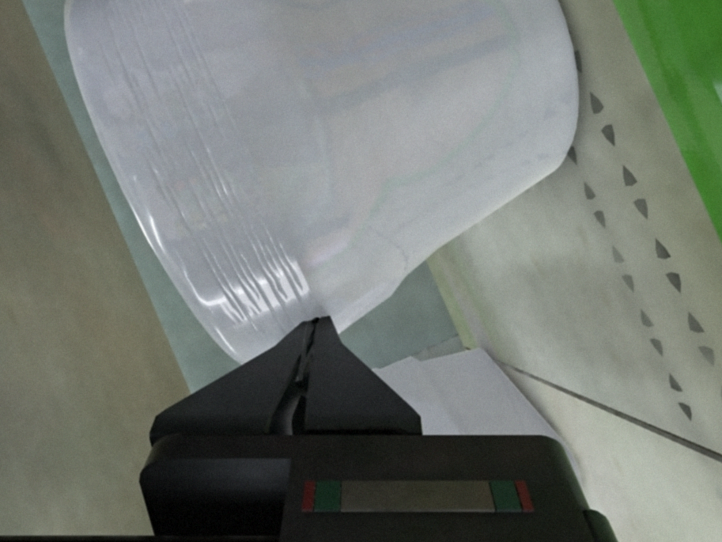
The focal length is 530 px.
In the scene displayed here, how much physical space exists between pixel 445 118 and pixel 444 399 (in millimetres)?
288

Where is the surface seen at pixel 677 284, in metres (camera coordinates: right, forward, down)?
(0.099, 0.166, 0.004)

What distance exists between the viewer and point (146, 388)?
414mm

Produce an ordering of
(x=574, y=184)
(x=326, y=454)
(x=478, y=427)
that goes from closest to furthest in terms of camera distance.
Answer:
1. (x=326, y=454)
2. (x=574, y=184)
3. (x=478, y=427)

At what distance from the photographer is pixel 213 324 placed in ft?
0.486

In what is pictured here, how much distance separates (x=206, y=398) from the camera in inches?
3.98

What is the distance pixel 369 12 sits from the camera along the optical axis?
0.147 metres

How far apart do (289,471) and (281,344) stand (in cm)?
5.2

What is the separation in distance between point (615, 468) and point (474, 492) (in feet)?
0.798

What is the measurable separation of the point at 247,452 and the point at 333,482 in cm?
1.5

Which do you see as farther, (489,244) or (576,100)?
(489,244)

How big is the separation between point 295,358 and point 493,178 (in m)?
0.091

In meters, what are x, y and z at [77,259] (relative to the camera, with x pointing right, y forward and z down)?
(-0.208, 0.390, -0.009)

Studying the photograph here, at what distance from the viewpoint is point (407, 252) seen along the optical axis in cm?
17.2

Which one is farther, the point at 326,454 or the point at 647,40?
the point at 647,40

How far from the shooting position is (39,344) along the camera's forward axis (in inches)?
11.73

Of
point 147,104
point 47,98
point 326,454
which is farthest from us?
point 47,98

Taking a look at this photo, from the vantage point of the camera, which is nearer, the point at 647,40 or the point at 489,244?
the point at 647,40

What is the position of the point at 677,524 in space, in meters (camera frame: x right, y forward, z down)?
(0.141, 0.238, 0.113)

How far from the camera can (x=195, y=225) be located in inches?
5.23

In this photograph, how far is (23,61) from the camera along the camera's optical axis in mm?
451

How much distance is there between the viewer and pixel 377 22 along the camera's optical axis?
0.481 feet

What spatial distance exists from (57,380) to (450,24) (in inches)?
10.98
